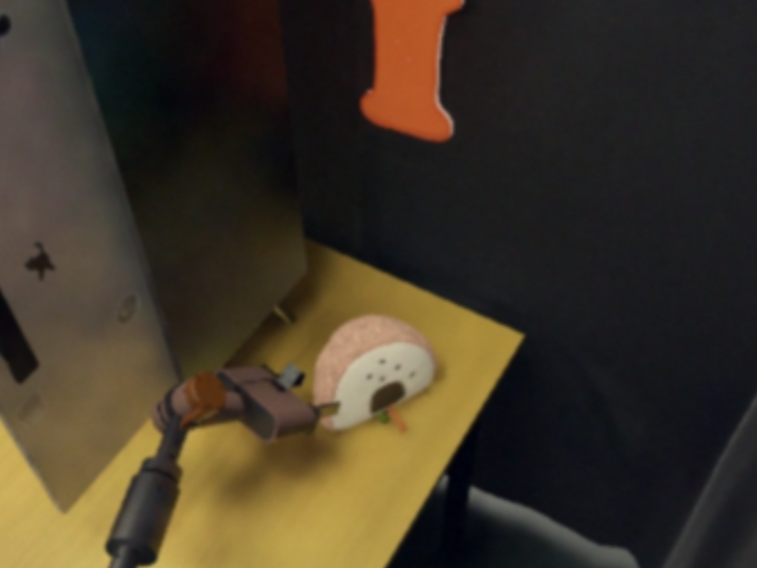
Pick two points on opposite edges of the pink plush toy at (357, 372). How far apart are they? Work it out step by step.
Physical size ≈ 20.6 cm
Opposite edges: (315, 371), (434, 375)
Size in pixels = √((434 - 315)² + (375 - 371)²) = 119 px
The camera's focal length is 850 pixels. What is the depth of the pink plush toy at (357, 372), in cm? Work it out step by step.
Distance = focal length × physical size / size in pixels = 850 × 20.6 / 119 = 147.1 cm
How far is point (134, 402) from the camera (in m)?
1.231
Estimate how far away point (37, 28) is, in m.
0.825
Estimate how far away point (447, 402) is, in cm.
146.2
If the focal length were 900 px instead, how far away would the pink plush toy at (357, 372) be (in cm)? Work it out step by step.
Distance = focal length × physical size / size in pixels = 900 × 20.6 / 119 = 155.8 cm
